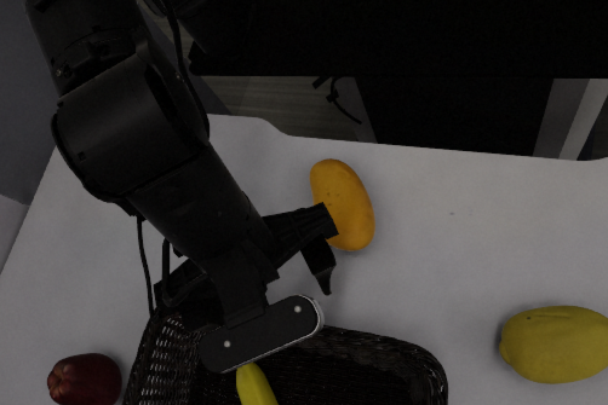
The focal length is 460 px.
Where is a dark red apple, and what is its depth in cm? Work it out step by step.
Position in the image: (95, 393)
Endpoints: (47, 383), (122, 383)
Apparent size = 122 − 47 = 75 px
Real size ≈ 8.6 cm
Distance = focal length × real size / apparent size = 460 × 8.6 / 75 = 52.7 cm
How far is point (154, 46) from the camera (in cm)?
22.0
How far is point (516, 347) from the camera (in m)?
0.38
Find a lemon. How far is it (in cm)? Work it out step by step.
Position in the image: (569, 331)
Endpoints: (561, 306), (561, 383)
Apparent size = 383 − 306 = 77 px
Real size ≈ 6.1 cm
Distance = focal length × real size / apparent size = 460 × 6.1 / 77 = 36.4 cm
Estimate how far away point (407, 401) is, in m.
0.43
